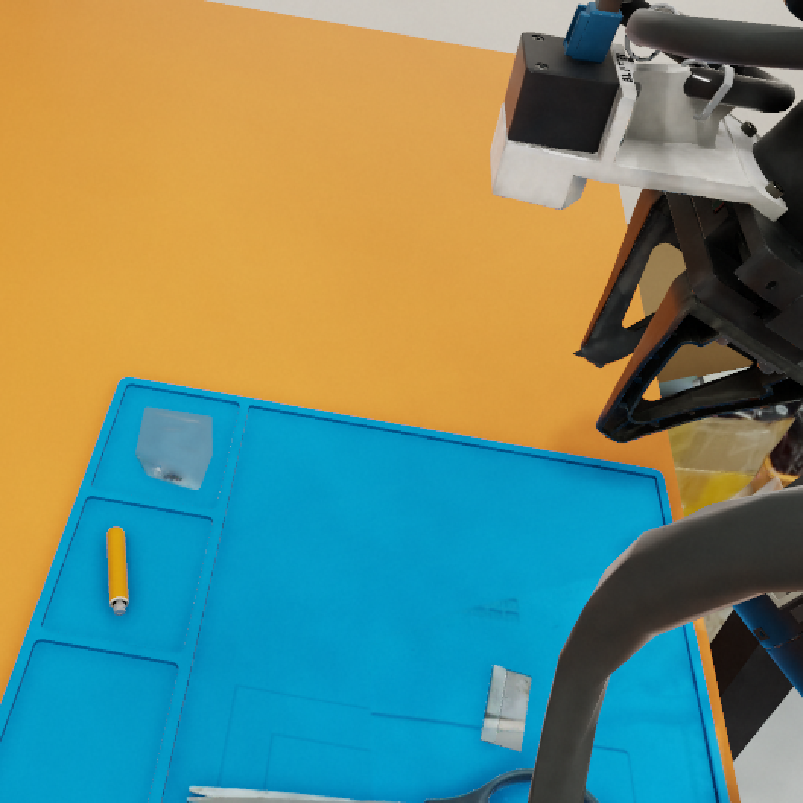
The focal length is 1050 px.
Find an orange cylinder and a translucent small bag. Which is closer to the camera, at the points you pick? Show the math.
Orange cylinder: at (114, 578), depth ≈ 46.4 cm
Translucent small bag: at (181, 444), depth ≈ 53.5 cm
Compare the depths: 46.4 < 53.5
Closer: orange cylinder
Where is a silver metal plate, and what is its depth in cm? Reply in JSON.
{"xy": [508, 691], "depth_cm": 45.6}
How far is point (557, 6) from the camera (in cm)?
175.2
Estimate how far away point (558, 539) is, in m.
0.53
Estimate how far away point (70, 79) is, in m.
0.81
